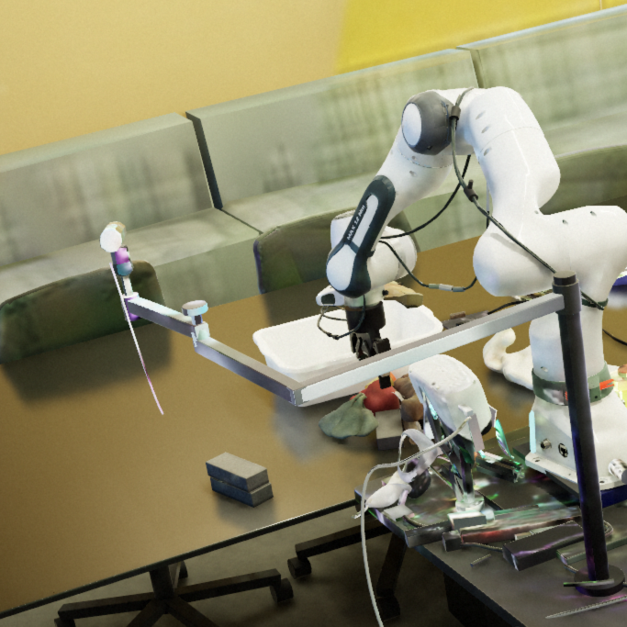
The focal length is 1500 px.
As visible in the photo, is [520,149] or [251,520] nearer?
[520,149]

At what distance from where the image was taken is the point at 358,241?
2670mm

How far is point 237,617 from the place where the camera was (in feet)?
12.327

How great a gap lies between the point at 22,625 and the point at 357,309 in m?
1.556

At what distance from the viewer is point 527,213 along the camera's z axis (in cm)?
224.0

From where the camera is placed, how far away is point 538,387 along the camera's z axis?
7.619 ft

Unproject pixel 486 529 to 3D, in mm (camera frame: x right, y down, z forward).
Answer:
(257, 321, 2224)

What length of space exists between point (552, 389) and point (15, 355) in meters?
1.746

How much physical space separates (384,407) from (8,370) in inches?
42.65

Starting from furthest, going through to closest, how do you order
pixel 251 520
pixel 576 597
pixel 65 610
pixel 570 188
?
pixel 570 188, pixel 65 610, pixel 251 520, pixel 576 597

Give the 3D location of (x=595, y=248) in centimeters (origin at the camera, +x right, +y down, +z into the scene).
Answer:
(41.9, -9.7, 222.8)

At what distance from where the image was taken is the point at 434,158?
101.08 inches

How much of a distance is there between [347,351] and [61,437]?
2.137 ft

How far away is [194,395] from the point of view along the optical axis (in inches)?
127.40

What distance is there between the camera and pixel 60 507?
2814 mm

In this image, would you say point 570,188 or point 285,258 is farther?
point 570,188

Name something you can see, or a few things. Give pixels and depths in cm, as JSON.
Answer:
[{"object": "chair", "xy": [162, 576], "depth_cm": 363.5}, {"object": "plush toy", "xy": [370, 397], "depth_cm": 293.0}, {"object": "long gray block", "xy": [254, 495], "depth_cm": 267.7}]

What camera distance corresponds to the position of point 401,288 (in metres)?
2.912
